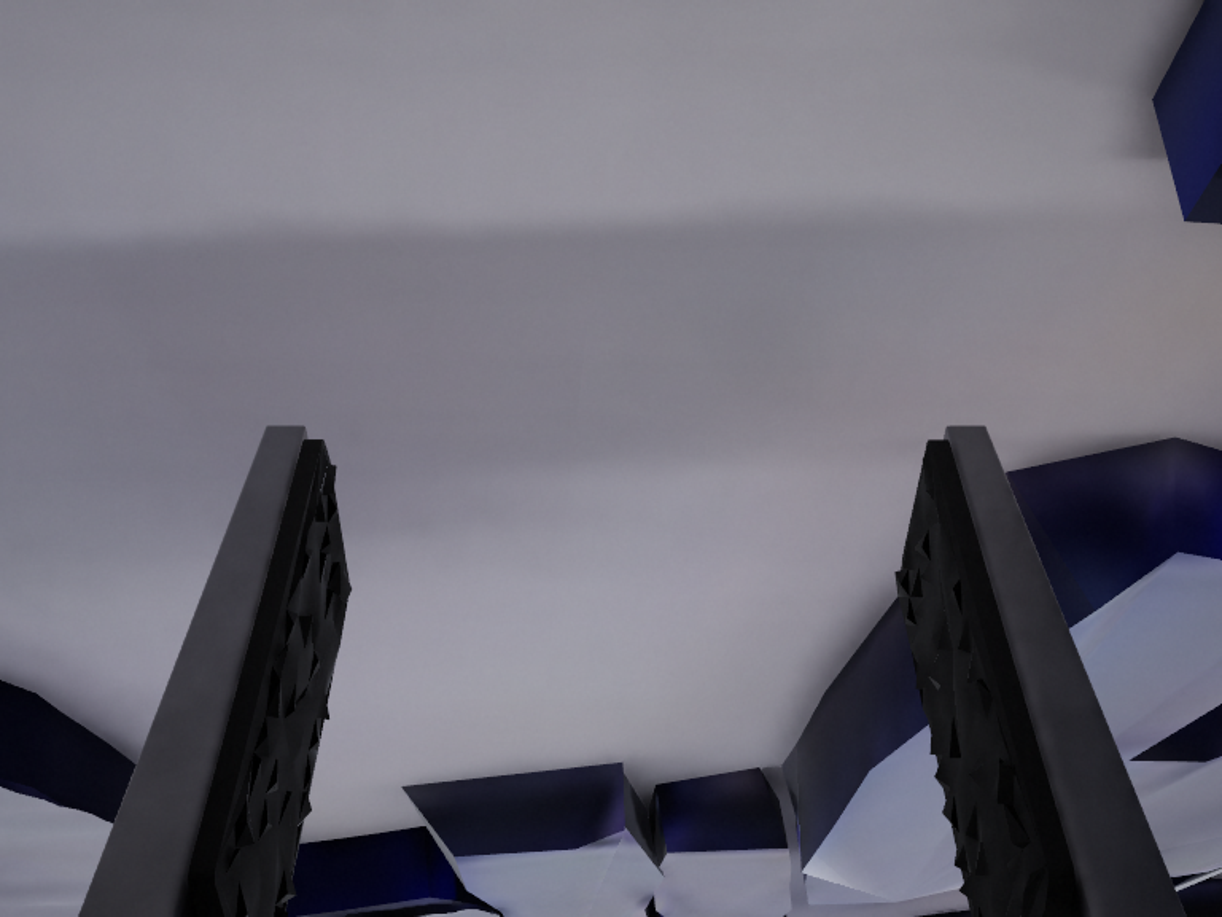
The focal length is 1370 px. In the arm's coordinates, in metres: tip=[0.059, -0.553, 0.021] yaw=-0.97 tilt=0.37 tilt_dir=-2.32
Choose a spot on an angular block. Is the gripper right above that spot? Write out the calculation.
Angular block: at (533, 846)
Where the gripper would land: (585, 113)
Offset right in the picture ≈ -0.024 m
Offset up in the picture ≈ -0.301 m
Picture right, in the arm's axes = (cos(yaw), sin(yaw)) = (cos(-0.97), sin(-0.97)) = (0.565, -0.825)
Picture up, in the arm's axes = (-sin(yaw), cos(yaw)) = (0.825, 0.565)
Move = offset right · picture right + offset up · picture up = -0.024 · (0.565, -0.825) + (-0.301) · (0.825, 0.565) = (-0.262, -0.150) m
Goal = tip + move = (0.059, -0.553) + (-0.262, -0.150) = (-0.203, -0.703) m
Length of the move = √((-0.262)² + (-0.150)²) = 0.302 m
Lined up (within 0.02 m)? 0.302 ≥ 0.02, so no
